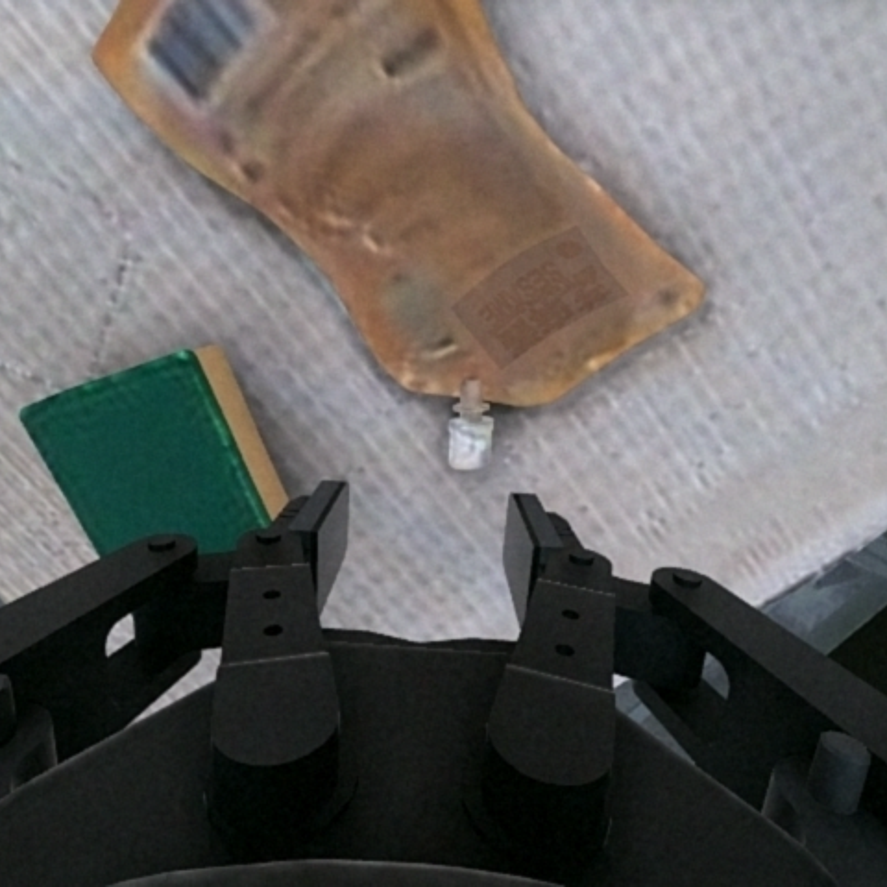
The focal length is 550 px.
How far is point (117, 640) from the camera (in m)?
0.251
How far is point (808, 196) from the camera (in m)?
0.204
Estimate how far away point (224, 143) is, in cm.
17.7
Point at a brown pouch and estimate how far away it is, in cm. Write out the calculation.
Location: (462, 252)
Edges: (306, 254), (505, 61)
Span in the image = √((505 - 306)² + (254 - 61)²) = 277 px
True span ≈ 9.1 cm
Depth = focal length × true span / span in the image = 550 × 9.1 / 277 = 18.1 cm
